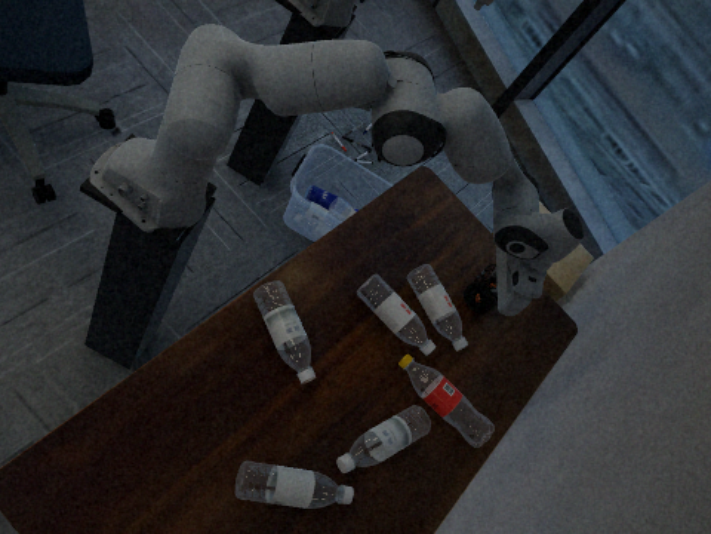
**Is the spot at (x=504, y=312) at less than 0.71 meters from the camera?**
nope

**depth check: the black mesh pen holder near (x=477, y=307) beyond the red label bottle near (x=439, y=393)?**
yep

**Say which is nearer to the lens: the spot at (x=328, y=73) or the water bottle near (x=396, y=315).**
The spot at (x=328, y=73) is nearer.

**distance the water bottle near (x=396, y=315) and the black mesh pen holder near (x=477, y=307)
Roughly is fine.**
The distance is about 0.3 meters.

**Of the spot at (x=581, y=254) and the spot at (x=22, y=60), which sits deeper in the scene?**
The spot at (x=581, y=254), I'd say.

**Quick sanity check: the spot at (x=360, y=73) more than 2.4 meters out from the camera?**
nope

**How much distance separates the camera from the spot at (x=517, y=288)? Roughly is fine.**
1.4 meters.

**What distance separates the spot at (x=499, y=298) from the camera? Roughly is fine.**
It's about 1.5 meters away.

